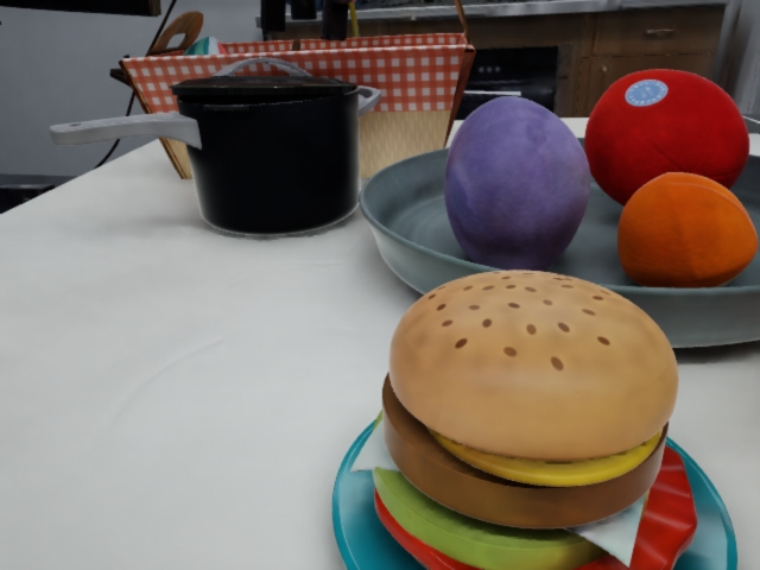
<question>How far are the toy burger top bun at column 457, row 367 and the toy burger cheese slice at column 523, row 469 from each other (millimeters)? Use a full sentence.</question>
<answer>The distance of the toy burger top bun at column 457, row 367 from the toy burger cheese slice at column 523, row 469 is about 23 mm.</answer>
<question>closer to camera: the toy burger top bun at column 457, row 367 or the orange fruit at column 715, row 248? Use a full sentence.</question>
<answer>Between the orange fruit at column 715, row 248 and the toy burger top bun at column 457, row 367, the nearer to the camera turns out to be the toy burger top bun.</answer>
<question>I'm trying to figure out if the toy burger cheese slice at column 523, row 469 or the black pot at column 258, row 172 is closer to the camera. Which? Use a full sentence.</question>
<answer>Depth-wise, of the toy burger cheese slice at column 523, row 469 and the black pot at column 258, row 172, the nearer is the toy burger cheese slice.</answer>
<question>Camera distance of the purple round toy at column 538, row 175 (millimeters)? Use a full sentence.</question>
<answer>The purple round toy at column 538, row 175 sits 249 mm from the camera.</answer>
